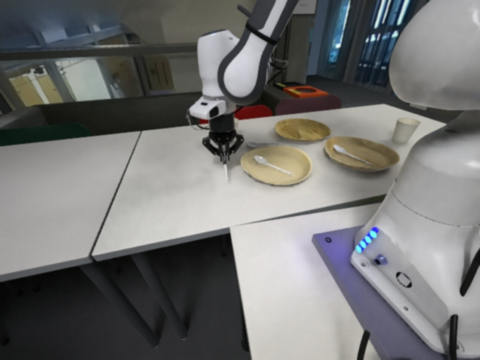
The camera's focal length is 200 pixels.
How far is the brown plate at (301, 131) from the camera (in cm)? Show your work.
Actual span: about 25.9 cm
Edges: (275, 130), (330, 130)
Span in the image = 330 - 275 = 55 px
Depth = focal length * actual span / span in the image = 200 * 25.9 / 55 = 94.2 cm
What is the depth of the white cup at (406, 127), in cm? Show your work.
Actual span: about 10.9 cm
Edges: (403, 143), (409, 118)
Span in the image = sqrt((409 - 403)^2 + (143 - 118)^2) = 26 px
Depth = focal length * actual span / span in the image = 200 * 10.9 / 26 = 83.8 cm
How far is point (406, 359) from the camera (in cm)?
26.7
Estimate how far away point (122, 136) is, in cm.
98.4
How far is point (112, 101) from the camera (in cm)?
188.3
